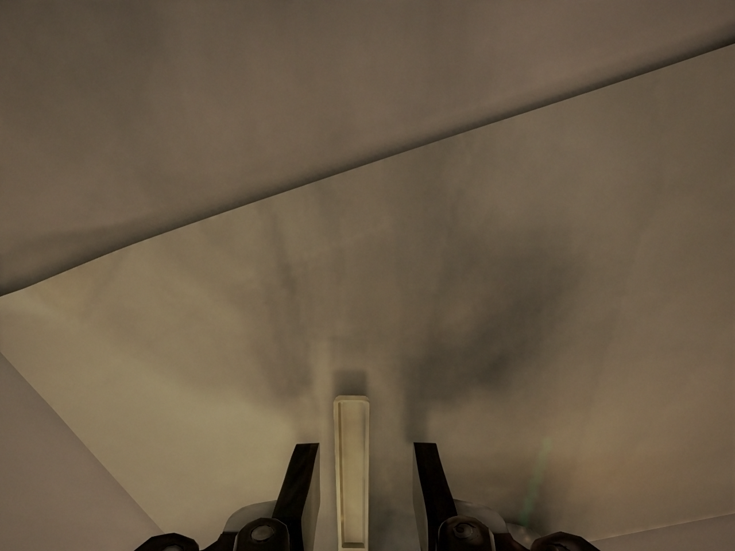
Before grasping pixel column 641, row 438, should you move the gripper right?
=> yes
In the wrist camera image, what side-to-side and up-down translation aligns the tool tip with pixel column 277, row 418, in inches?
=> Just 1.2in left and 0.5in up.
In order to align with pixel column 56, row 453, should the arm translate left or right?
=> That's left.
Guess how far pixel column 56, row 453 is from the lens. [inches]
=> It's roughly 6.6in from the lens.
